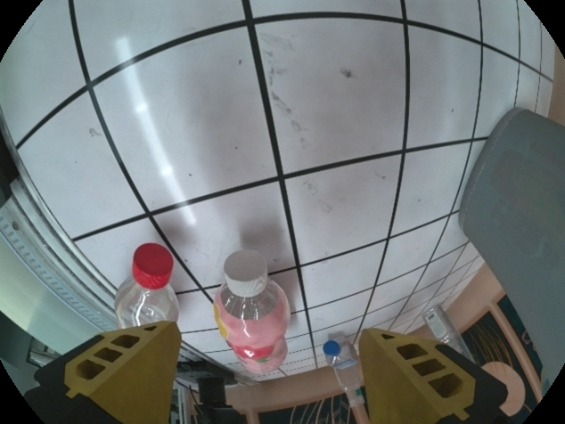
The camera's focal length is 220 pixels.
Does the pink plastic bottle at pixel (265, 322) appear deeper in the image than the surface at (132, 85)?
yes
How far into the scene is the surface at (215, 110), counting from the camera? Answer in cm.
11.1 cm
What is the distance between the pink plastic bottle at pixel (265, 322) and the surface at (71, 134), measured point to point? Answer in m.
0.192 m
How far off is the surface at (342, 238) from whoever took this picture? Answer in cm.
19.7 cm
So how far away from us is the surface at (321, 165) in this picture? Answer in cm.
14.7 cm
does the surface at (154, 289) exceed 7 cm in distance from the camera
yes
